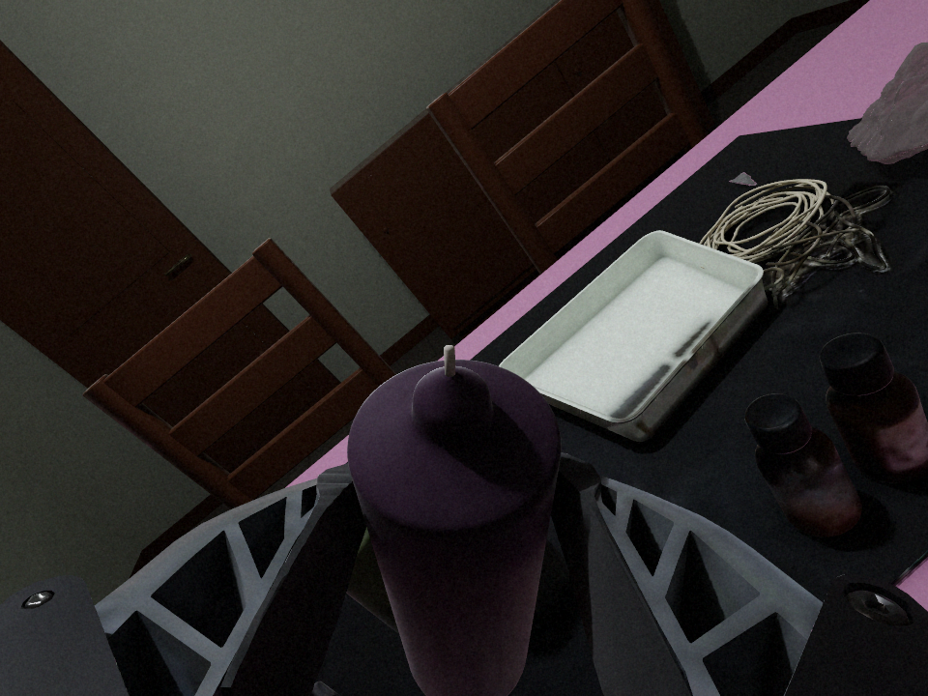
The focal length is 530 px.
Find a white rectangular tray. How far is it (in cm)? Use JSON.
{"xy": [613, 340], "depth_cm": 41.2}
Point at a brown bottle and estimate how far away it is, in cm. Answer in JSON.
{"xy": [904, 443], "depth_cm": 20.5}
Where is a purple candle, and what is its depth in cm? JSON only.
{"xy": [450, 587], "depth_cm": 9.7}
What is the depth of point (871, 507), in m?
0.22
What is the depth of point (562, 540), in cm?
10.5
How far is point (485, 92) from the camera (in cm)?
83.9
